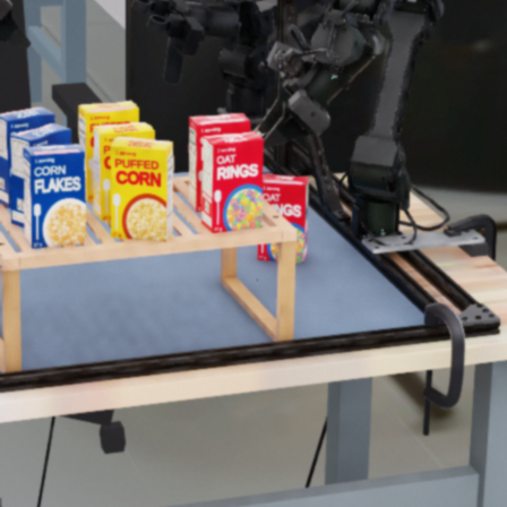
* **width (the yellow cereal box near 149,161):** 0.3 ft
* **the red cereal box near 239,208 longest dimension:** 0.4 ft
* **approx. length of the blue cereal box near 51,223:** 0.4 ft
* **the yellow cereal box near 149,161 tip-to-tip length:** 0.4 ft
